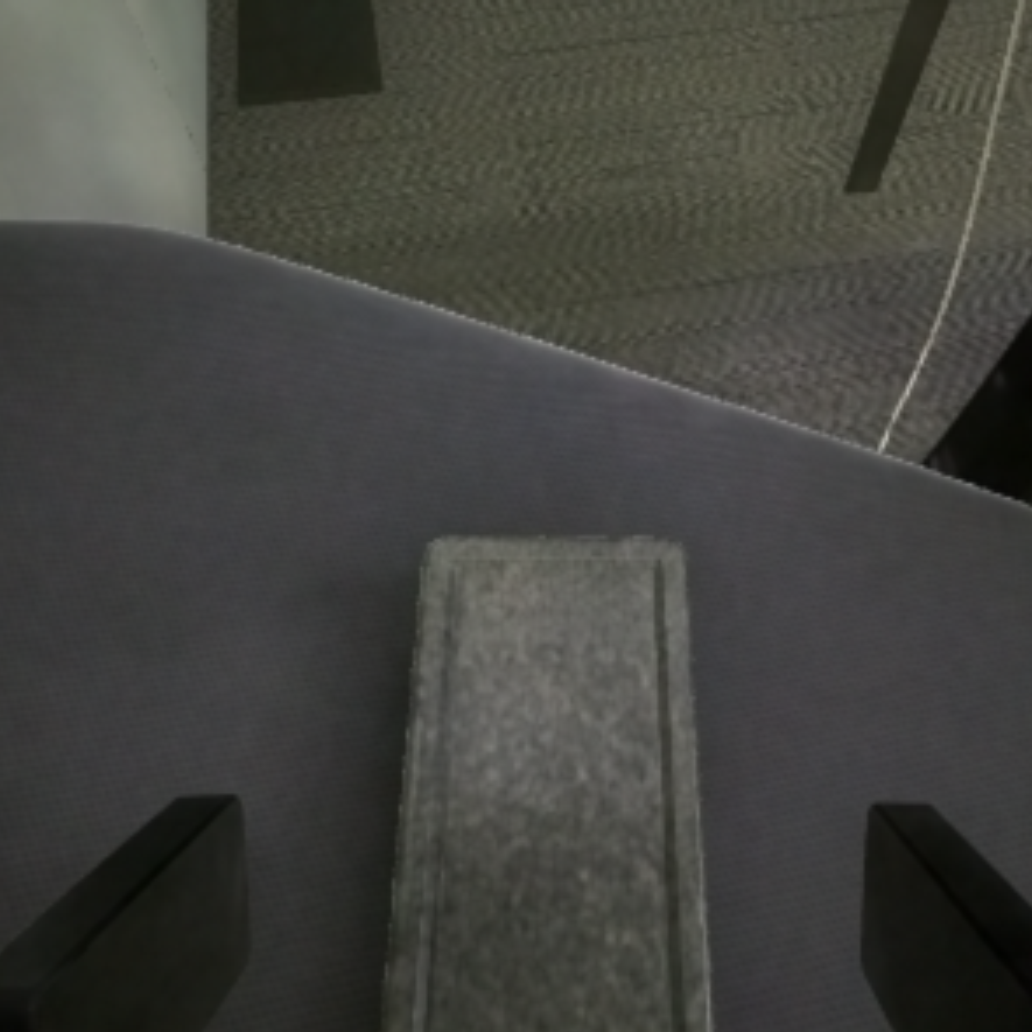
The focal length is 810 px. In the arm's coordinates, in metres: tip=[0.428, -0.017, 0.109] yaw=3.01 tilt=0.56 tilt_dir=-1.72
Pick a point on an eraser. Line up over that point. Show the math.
Eraser: pixel (522, 729)
Spot straight below the gripper: (562, 862)
Gap right in the image ≈ -0.007 m
Gap up in the image ≈ 0.020 m
Image right, in the arm's axes = (cos(yaw), sin(yaw)) = (cos(3.01), sin(3.01)) = (-0.991, 0.131)
Image up, in the arm's axes = (-sin(yaw), cos(yaw)) = (-0.131, -0.991)
Move = gap right × image right + gap up × image up = -0.007 × (-0.991, 0.131) + 0.020 × (-0.131, -0.991) = (0.004, -0.021) m
New position = tip + move = (0.428, -0.017) + (0.004, -0.021) = (0.432, -0.038) m
Length of the move = √(0.004² + (-0.021)²) = 0.021 m
Lined up before moving (within 0.02 m)? 0.021 ≥ 0.02, so no
